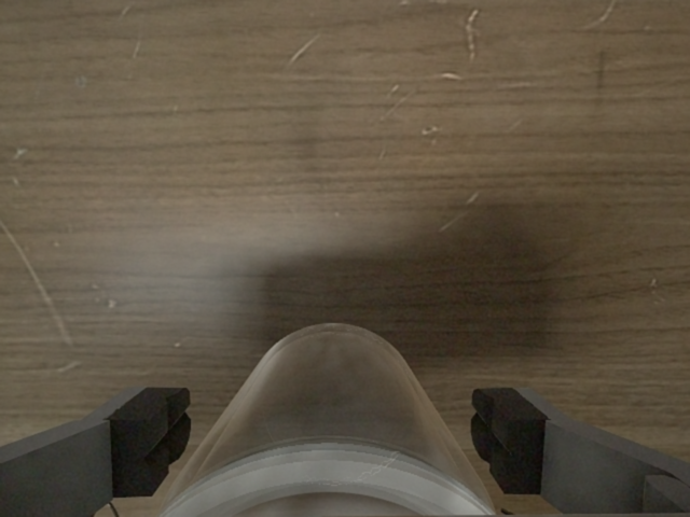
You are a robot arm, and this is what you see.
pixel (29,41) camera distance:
12.3 centimeters.
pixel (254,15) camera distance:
12.4 centimeters.
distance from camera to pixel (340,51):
12.6 centimeters.
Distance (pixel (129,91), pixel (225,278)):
8.9 centimeters.
